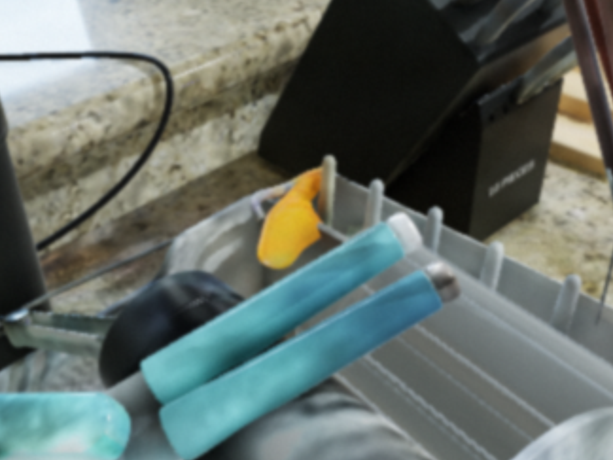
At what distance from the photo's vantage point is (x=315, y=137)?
60.8 centimetres

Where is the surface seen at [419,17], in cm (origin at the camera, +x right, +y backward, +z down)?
(6.8, -47.6, -12.8)

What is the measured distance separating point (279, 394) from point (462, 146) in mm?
288

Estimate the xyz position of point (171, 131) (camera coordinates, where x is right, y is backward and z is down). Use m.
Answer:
(-0.110, -0.624, -0.079)

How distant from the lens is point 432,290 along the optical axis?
28.0 cm

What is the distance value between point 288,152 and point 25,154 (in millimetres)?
218

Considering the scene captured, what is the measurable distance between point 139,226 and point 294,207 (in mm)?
212

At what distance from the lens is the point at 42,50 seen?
2.026ft

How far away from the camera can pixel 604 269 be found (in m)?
0.54

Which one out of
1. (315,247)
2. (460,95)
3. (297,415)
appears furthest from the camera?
(460,95)

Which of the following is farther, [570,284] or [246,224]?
[246,224]

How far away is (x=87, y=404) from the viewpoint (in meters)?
0.27

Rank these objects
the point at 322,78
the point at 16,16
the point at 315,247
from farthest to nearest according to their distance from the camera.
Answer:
1. the point at 16,16
2. the point at 322,78
3. the point at 315,247

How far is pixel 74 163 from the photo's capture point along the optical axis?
57.2 cm

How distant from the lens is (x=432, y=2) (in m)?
0.47

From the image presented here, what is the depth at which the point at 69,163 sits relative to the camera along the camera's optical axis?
1.867 feet

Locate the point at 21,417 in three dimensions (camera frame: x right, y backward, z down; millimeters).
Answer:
(-103, -273, 68)

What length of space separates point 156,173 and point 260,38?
13.7cm

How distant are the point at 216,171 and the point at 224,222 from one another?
0.22m

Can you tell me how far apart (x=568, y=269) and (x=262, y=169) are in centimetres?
26.8

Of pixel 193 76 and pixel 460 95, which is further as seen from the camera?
pixel 193 76

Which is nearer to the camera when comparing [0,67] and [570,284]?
[570,284]

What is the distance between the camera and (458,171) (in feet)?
1.74
